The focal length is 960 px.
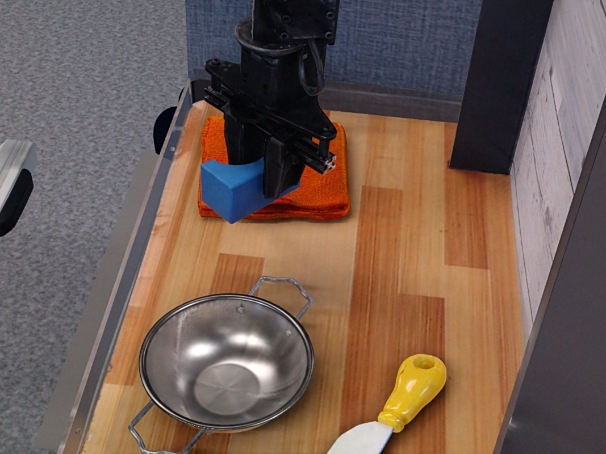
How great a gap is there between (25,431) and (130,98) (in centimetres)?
74.2

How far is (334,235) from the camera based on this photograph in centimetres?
65.9

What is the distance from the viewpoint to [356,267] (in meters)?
0.638

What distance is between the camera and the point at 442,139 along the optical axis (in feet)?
2.447

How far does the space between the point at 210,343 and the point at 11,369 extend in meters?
0.822

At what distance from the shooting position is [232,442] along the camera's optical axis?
1.746ft

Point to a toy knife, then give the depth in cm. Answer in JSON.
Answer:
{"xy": [410, 395], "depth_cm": 54.1}

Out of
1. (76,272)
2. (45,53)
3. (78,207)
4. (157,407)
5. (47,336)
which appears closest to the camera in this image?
(157,407)

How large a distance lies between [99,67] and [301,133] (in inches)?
54.26

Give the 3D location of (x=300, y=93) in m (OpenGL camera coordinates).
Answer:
(-0.002, 0.078, -0.558)

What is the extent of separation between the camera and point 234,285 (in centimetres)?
62.0

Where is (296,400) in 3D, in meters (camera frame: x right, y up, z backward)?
(-0.004, -0.094, -0.518)

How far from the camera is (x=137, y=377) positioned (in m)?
0.562

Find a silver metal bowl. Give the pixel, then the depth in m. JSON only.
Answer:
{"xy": [267, 368], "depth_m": 0.567}

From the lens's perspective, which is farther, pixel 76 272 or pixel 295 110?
pixel 76 272

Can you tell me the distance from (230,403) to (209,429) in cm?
4.8

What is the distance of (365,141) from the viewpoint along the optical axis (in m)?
0.739

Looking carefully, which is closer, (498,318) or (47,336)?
(498,318)

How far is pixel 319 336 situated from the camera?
59.2 centimetres
